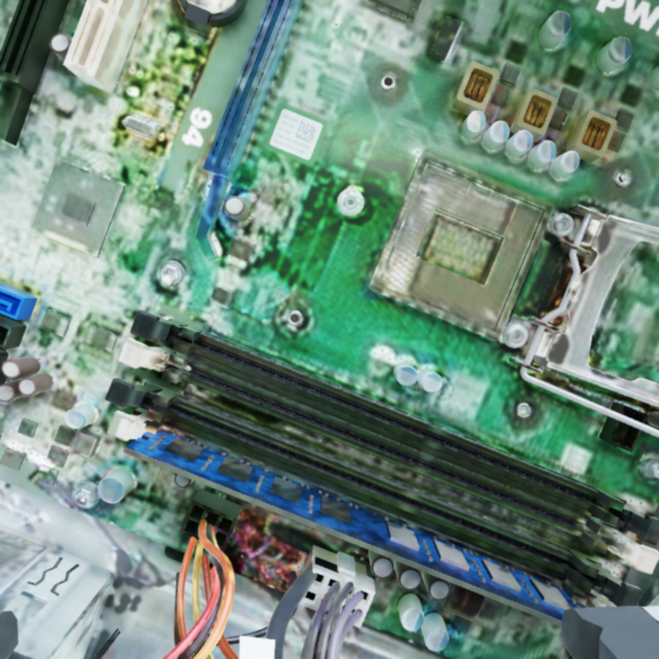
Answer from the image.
Is the point at (117, 464) in front of the memory module at (293, 498), as seen from the camera? Write 1 for yes and 0 for no. Answer: 0
What distance separates the point at (634, 232) from the camera? Roughly is fine. Reply in plain English. Answer: From where the picture was taken, the point at (634, 232) is about 17 cm away.
How far does the camera sit from the point at (85, 95)? Roughly is fine. Reply in plain English. Answer: Along the camera's viewing axis, the point at (85, 95) is 18 cm out.
From this vantage point, how far off is the point at (82, 341)? Roughly is fine. Reply in plain English. Answer: The camera is separated from the point at (82, 341) by 18 cm.
How far does the camera sit from the point at (39, 437)? Roughly is fine. Reply in plain English. Answer: Relative to the camera, the point at (39, 437) sits at a depth of 18 cm.
depth from camera for the point at (311, 145)
Roughly is fine. Reply in plain English. Answer: In this image, the depth of the point at (311, 145) is roughly 18 cm.
